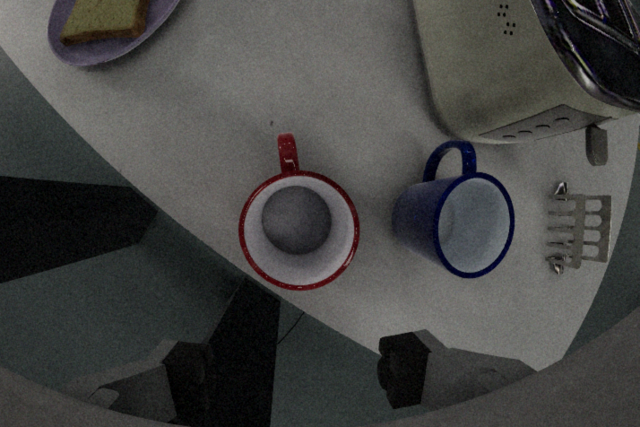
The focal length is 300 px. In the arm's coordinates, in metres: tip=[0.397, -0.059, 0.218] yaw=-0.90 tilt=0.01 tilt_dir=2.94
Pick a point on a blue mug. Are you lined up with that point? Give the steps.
Blue mug: pixel (434, 215)
Where the gripper would land: (291, 253)
Error right in the image ≈ 0.092 m
Error up in the image ≈ 0.034 m
Image right, in the arm's axes = (cos(yaw), sin(yaw)) = (cos(-0.90), sin(-0.90)) = (0.622, -0.783)
Image up, in the arm's axes = (-sin(yaw), cos(yaw)) = (0.783, 0.622)
Move = error right * image right + error up * image up = 0.092 * (0.622, -0.783) + 0.034 * (0.783, 0.622) = (0.084, -0.051) m
Target = tip + move = (0.397, -0.059) + (0.084, -0.051) = (0.481, -0.110) m
Length of the move = sqrt(0.084^2 + (-0.051)^2) = 0.098 m
Lined up (within 0.02 m)? 0.098 >= 0.02, so no
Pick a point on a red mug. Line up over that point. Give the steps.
Red mug: pixel (291, 227)
Where the gripper would land: (291, 253)
Error right in the image ≈ 0.001 m
Error up in the image ≈ 0.024 m
Image right, in the arm's axes = (cos(yaw), sin(yaw)) = (cos(-0.90), sin(-0.90)) = (0.622, -0.783)
Image up, in the arm's axes = (-sin(yaw), cos(yaw)) = (0.783, 0.622)
Move = error right * image right + error up * image up = 0.001 * (0.622, -0.783) + 0.024 * (0.783, 0.622) = (0.019, 0.014) m
Target = tip + move = (0.397, -0.059) + (0.019, 0.014) = (0.416, -0.045) m
Length of the move = sqrt(0.019^2 + 0.014^2) = 0.024 m
Lined up before the move (within 0.02 m)? 0.024 >= 0.02, so no
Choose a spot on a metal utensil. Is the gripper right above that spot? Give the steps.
Metal utensil: pixel (577, 228)
Where the gripper would land: (291, 253)
Error right in the image ≈ 0.308 m
Error up in the image ≈ 0.000 m
Image right, in the arm's axes = (cos(yaw), sin(yaw)) = (cos(-0.90), sin(-0.90)) = (0.622, -0.783)
Image up, in the arm's axes = (-sin(yaw), cos(yaw)) = (0.783, 0.622)
Move = error right * image right + error up * image up = 0.308 * (0.622, -0.783) + 0.000 * (0.783, 0.622) = (0.192, -0.241) m
Target = tip + move = (0.397, -0.059) + (0.192, -0.241) = (0.589, -0.300) m
Length of the move = sqrt(0.192^2 + (-0.241)^2) = 0.308 m
Lined up (within 0.02 m)? 0.308 >= 0.02, so no
